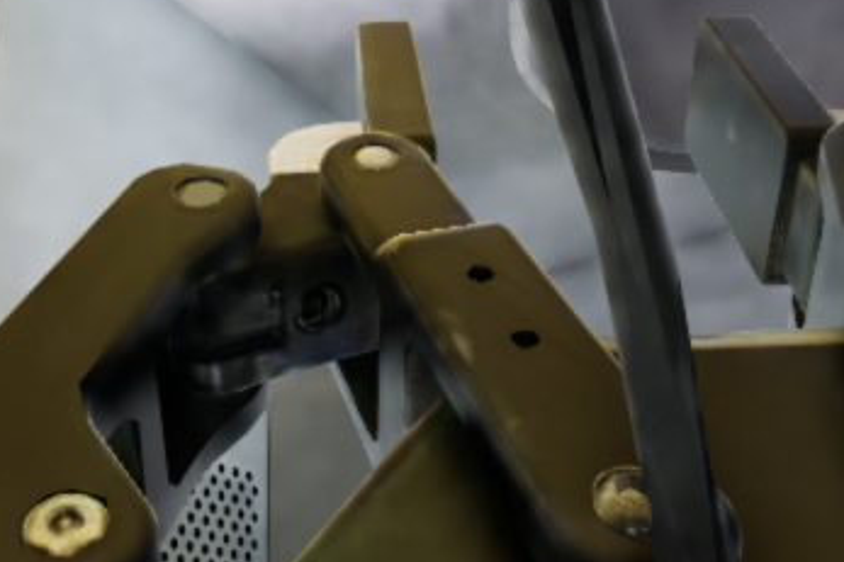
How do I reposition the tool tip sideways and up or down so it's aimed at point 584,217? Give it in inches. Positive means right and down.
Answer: [2.5, 6.7]
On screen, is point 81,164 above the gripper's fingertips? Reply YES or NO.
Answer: NO
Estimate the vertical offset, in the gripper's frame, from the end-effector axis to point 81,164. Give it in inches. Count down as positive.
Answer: 2.2
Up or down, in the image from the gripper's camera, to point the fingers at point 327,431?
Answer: down
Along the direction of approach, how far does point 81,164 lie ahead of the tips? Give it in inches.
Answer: 3.1
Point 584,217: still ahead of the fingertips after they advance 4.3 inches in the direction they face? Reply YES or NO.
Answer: YES
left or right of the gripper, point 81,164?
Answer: left
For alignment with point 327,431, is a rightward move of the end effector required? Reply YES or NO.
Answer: NO
